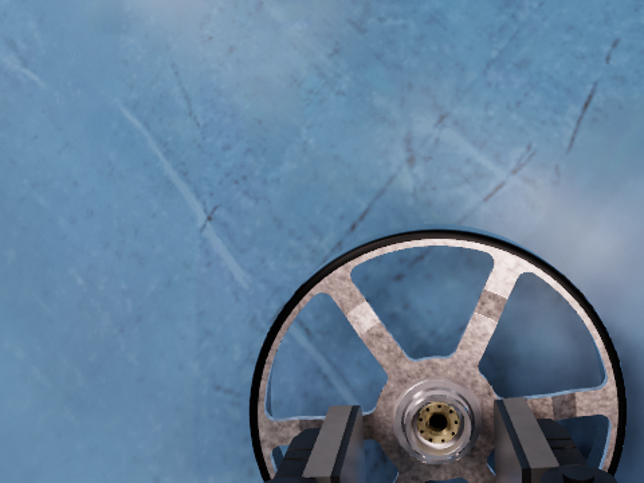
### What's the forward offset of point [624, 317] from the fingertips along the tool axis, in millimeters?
Looks like 30 mm.

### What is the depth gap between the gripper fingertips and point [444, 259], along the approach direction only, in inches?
About 1.8 in along the axis.

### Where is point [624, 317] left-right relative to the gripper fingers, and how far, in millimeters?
That's 51 mm right.

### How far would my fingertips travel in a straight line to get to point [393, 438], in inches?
Around 0.4 in, I'd say.

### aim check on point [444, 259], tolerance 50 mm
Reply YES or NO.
YES

